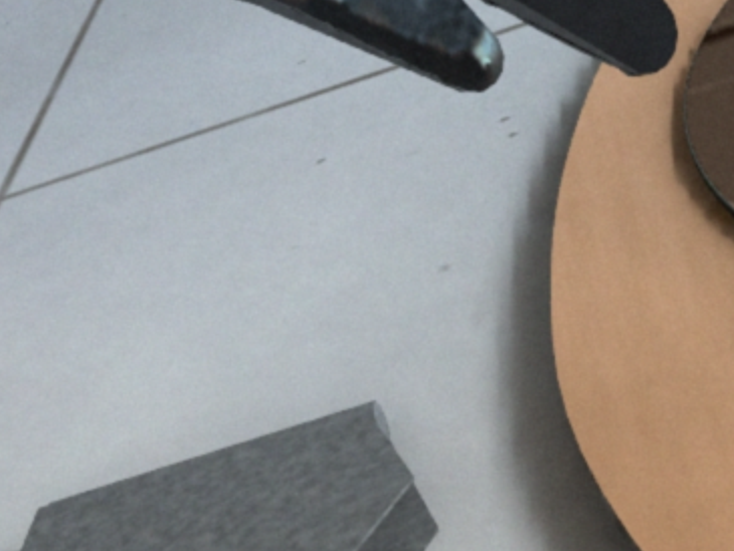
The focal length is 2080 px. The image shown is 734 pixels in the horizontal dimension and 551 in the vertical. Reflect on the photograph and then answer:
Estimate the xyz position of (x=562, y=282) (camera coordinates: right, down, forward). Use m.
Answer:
(0.043, 0.002, 0.459)

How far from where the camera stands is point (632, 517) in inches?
14.64

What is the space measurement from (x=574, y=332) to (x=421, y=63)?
176 mm

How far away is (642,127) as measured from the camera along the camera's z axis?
51.4cm

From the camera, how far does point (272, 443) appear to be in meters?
0.44

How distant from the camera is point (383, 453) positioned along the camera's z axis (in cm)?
42.1

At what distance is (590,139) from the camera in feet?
1.70

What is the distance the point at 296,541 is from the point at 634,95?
0.593ft

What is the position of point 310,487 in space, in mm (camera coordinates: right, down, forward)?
(-11, 43, 421)

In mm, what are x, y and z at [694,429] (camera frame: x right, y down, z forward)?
(62, 29, 389)

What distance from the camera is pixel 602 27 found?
0.744ft

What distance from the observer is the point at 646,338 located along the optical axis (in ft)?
1.39

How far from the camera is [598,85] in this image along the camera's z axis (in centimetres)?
54.7

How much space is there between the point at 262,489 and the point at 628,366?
79 millimetres

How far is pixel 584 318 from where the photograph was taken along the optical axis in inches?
17.38
